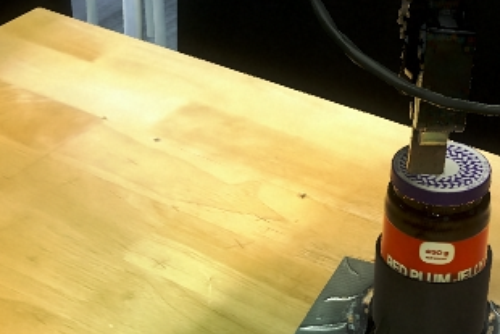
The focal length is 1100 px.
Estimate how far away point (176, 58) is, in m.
1.14
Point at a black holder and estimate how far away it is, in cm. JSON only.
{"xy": [405, 331], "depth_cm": 74.6}
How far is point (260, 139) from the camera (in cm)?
100.3
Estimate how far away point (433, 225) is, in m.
0.70
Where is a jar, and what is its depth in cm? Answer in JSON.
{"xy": [457, 239], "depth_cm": 70.4}
